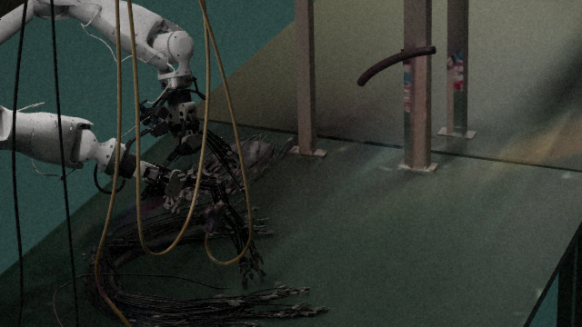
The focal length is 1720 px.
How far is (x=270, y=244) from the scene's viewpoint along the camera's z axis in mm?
4193

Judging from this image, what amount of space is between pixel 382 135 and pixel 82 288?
3.674 feet

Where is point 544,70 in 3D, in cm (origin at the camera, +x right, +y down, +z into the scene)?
(76.3, -28.1, 517.7)

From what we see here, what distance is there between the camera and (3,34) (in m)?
3.966

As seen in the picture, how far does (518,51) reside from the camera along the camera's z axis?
532.8 cm

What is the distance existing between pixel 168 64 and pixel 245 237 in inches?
17.46

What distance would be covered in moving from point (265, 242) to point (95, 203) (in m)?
0.500

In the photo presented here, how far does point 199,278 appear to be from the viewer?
404.5 centimetres

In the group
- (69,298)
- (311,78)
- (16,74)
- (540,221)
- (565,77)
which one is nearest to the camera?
(16,74)

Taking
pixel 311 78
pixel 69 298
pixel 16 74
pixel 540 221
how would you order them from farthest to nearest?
pixel 311 78, pixel 540 221, pixel 69 298, pixel 16 74

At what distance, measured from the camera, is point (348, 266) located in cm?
407.8

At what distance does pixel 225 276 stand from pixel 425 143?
75.8cm

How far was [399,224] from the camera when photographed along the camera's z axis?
427.1 centimetres

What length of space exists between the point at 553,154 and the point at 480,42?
874 millimetres

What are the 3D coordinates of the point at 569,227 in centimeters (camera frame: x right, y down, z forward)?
(68.5, 15.8, 422.5)

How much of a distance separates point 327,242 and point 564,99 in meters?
1.107

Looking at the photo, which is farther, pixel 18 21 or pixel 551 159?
pixel 551 159

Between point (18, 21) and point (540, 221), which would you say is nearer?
point (18, 21)

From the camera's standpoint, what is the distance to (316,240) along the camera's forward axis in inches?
165.68

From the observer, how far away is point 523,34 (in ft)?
17.904

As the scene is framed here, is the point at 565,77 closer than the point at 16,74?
No

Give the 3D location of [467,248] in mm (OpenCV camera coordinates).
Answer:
(426, 205, 4142)

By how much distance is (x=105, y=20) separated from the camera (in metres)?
4.025
